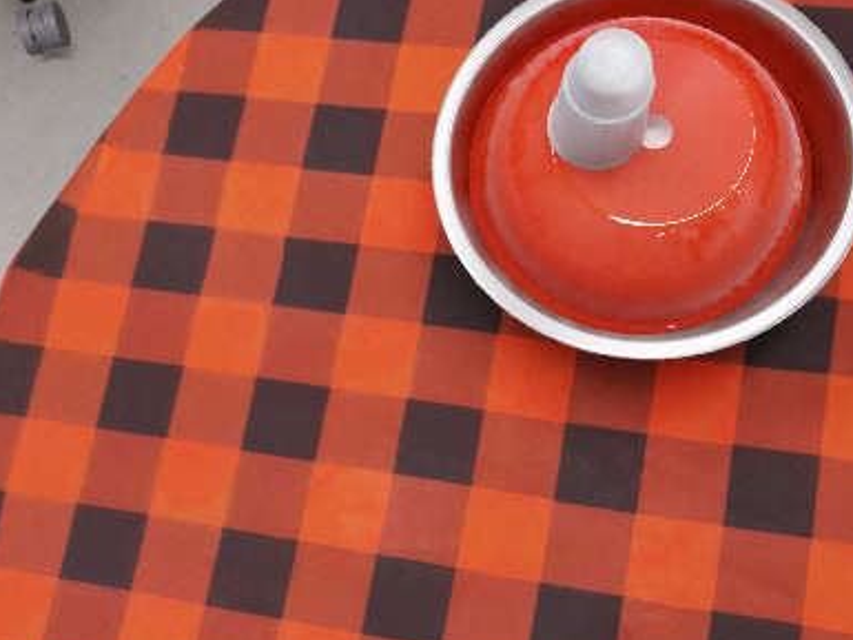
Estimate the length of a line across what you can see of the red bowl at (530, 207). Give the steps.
Physical size ≈ 15.8 cm
Opposite edges: (469, 174), (810, 174)
Size in the image = 810 - 469 = 341 px
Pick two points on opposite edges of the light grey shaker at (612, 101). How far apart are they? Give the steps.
Physical size ≈ 3.7 cm
Opposite edges: (560, 84), (646, 113)
Size in the image = sqrt((646 - 560)^2 + (113 - 84)^2) = 91 px
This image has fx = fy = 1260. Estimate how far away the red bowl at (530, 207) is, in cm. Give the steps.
Distance = focal length * physical size / size in the image = 1260 * 15.8 / 341 = 58.4 cm
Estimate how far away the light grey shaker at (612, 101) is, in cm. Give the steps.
Distance = focal length * physical size / size in the image = 1260 * 3.7 / 91 = 51.2 cm
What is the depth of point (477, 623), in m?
0.612
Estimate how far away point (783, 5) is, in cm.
59.0
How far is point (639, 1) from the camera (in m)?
0.617
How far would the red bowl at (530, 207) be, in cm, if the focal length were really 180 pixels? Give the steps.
Distance = focal length * physical size / size in the image = 180 * 15.8 / 341 = 8.3 cm
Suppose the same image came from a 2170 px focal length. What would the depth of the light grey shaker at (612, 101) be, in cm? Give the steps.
Distance = focal length * physical size / size in the image = 2170 * 3.7 / 91 = 88.2 cm
